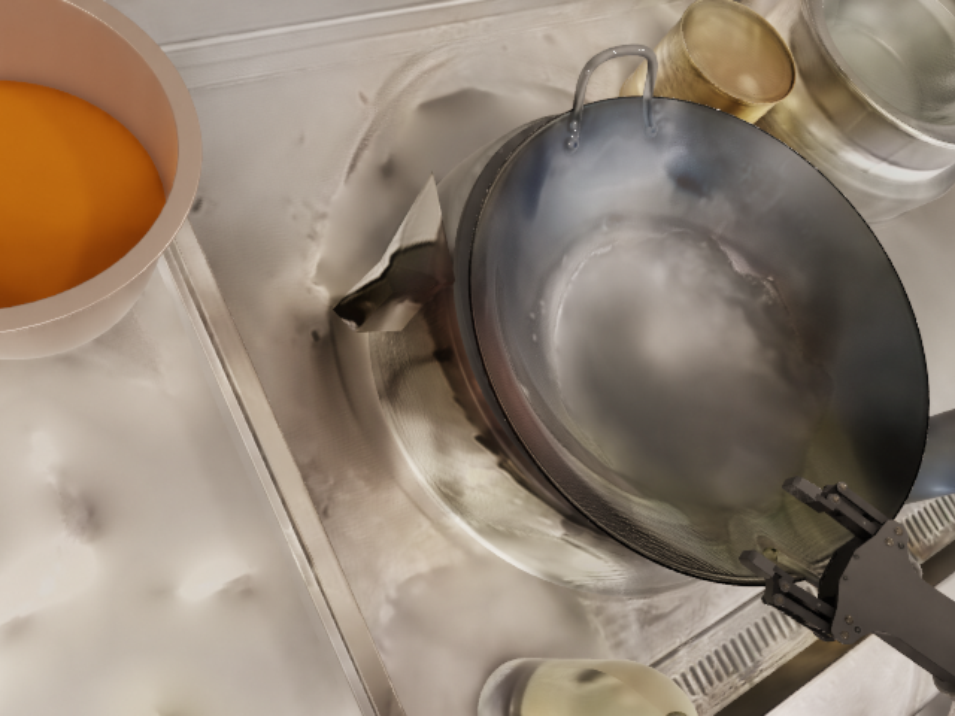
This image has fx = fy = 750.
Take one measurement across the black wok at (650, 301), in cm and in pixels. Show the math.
Physical span: about 46.2 cm
Endpoints: (496, 172), (899, 510)
Apparent span = sqrt((899 - 496)^2 + (510 - 172)^2) = 526 px
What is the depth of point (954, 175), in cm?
103.8
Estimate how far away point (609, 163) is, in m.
0.738
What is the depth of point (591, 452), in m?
0.656
